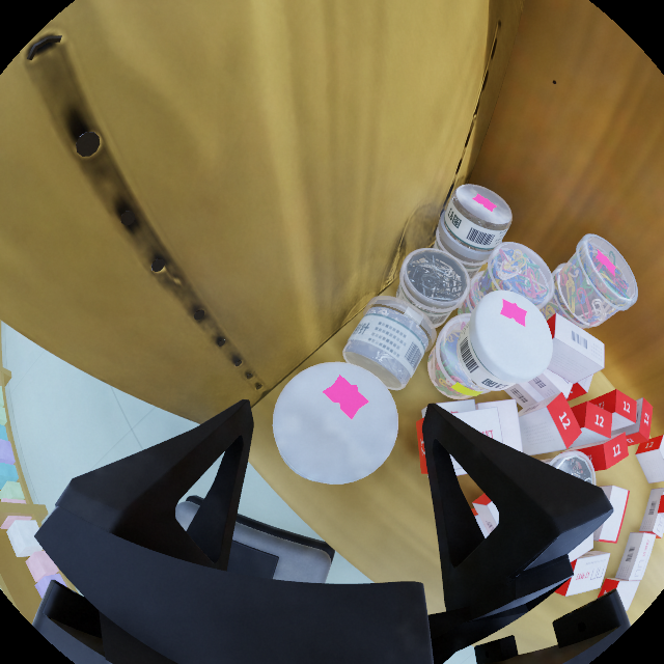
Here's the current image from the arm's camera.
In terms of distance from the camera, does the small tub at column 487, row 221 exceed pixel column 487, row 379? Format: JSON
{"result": true}
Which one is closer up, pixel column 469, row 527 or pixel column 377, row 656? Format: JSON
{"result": "pixel column 377, row 656"}
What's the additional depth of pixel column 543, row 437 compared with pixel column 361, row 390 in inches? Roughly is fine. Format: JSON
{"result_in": 1}
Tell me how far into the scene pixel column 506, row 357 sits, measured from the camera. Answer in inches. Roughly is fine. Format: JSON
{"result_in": 5}
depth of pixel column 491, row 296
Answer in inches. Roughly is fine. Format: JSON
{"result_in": 6}
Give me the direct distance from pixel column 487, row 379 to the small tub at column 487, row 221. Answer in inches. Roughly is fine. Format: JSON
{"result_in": 4}
